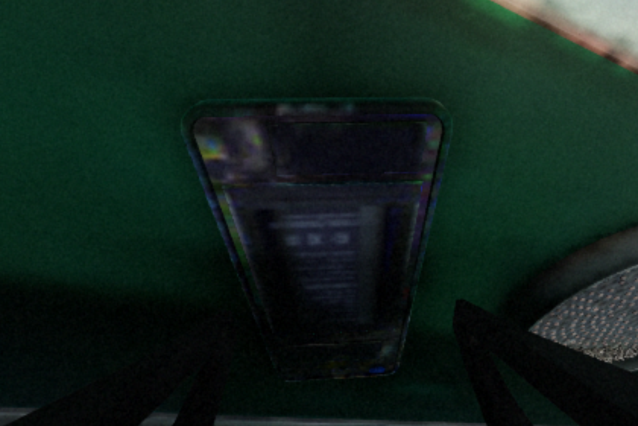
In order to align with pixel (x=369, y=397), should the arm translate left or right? right
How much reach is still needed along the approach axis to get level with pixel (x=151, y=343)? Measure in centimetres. about 2.8 centimetres
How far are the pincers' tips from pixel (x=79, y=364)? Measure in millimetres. about 164 millimetres
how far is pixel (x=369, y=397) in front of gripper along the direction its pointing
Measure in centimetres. about 5.6 centimetres
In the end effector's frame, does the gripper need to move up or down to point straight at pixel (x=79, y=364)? down
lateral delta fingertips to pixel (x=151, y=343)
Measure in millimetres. 104 millimetres left
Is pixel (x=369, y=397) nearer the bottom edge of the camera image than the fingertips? yes
